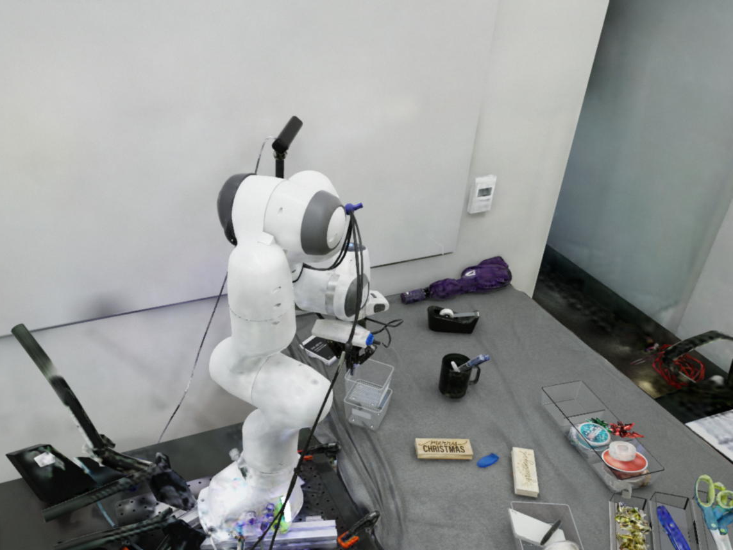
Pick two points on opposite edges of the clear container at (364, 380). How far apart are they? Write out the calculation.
Actual span ≈ 11.9 cm
Opposite edges: (359, 404), (373, 360)
Span in the image = √((373 - 359)² + (404 - 360)²) = 46 px
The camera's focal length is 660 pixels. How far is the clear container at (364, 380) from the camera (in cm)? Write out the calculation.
Depth = focal length · actual span / span in the image = 660 · 11.9 / 46 = 170.7 cm
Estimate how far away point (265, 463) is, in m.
1.280
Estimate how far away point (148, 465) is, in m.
1.445
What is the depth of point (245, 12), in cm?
155.1
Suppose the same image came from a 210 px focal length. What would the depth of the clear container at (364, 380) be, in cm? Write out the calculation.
Depth = focal length · actual span / span in the image = 210 · 11.9 / 46 = 54.3 cm
